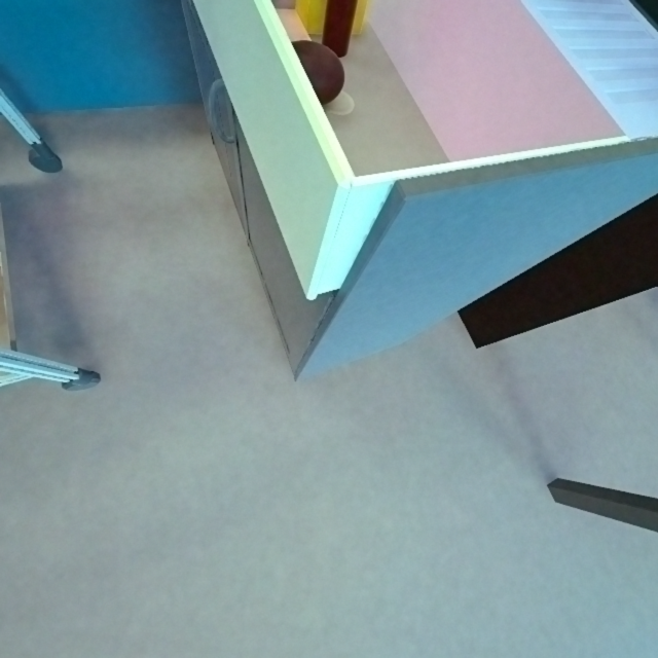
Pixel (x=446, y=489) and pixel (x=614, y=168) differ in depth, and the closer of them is pixel (x=614, y=168).
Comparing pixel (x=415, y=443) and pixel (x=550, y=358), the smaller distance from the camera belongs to pixel (x=415, y=443).
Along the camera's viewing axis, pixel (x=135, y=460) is 50.8 cm out.
